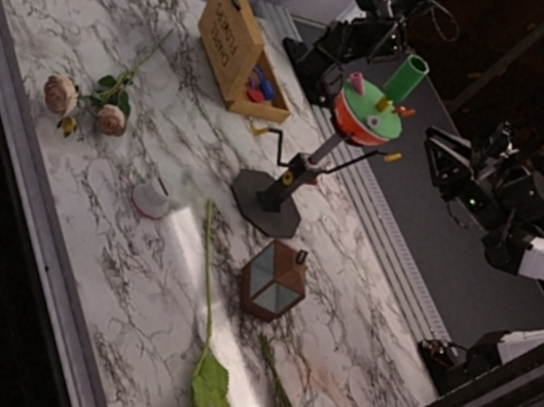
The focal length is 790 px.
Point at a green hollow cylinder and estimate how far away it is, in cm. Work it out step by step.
Position in the image: (401, 78)
Edges: (386, 99), (422, 59)
Size in the image = sqrt((422 - 386)**2 + (99 - 59)**2) = 54 px
Real size ~ 8.0 cm
Depth = focal length * real size / size in the image = 790 * 8.0 / 54 = 117.0 cm
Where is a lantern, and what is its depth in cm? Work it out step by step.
Position in the image: (277, 266)
Edges: (269, 322), (277, 239)
Size in the image = sqrt((277 - 269)**2 + (322 - 239)**2) = 83 px
Real size ~ 13.9 cm
Depth = focal length * real size / size in the image = 790 * 13.9 / 83 = 132.3 cm
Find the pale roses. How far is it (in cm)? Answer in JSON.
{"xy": [106, 118], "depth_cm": 129.1}
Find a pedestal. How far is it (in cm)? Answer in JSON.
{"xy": [266, 207], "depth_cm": 145.7}
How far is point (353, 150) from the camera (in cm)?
178.8
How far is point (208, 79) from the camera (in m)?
1.595
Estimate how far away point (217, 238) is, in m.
1.358
